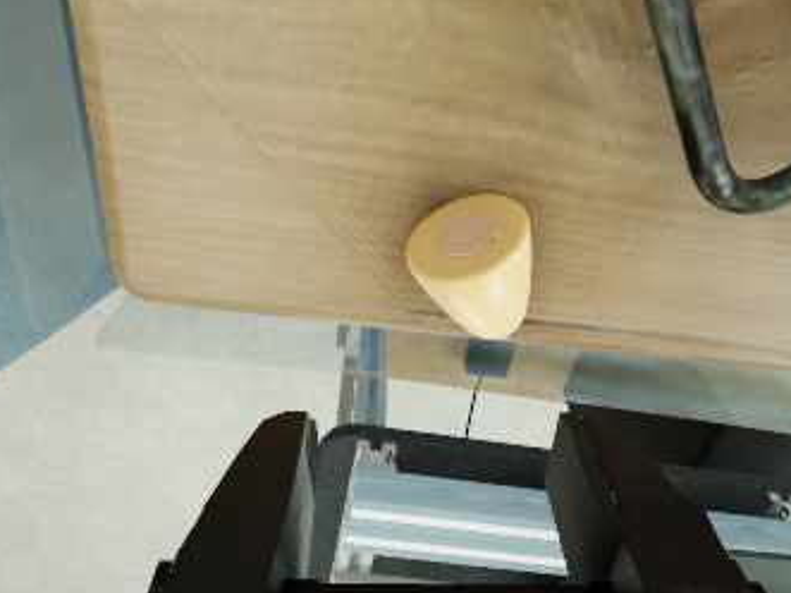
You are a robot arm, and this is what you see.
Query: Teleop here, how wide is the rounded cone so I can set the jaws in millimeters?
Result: 34 mm
